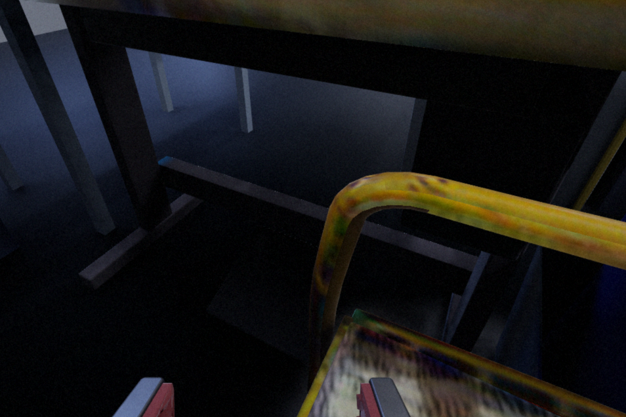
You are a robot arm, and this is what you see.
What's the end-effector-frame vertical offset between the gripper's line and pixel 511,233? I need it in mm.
24 mm up
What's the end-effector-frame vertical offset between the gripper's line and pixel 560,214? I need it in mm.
34 mm up
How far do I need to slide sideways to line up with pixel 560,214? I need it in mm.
127 mm right
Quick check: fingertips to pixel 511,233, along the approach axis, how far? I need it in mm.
about 89 mm
